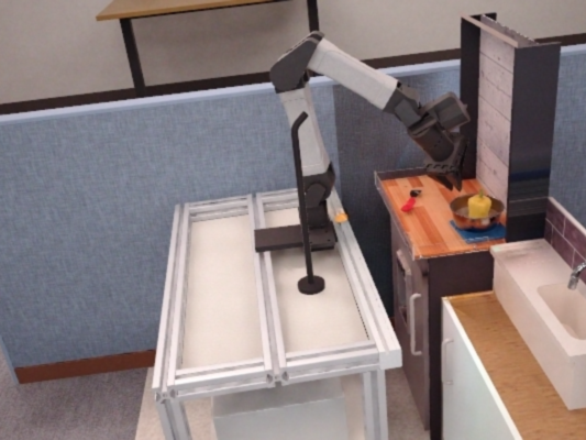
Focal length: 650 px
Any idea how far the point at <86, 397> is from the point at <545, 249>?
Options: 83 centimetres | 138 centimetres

138 centimetres

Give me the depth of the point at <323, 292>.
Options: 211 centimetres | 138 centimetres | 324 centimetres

138 centimetres

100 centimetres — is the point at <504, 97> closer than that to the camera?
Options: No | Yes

No

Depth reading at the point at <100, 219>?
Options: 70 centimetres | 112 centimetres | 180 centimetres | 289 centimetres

180 centimetres

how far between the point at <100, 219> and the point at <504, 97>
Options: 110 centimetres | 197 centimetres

110 centimetres

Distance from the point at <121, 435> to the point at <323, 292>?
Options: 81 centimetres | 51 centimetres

81 centimetres

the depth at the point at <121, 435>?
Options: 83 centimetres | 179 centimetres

179 centimetres

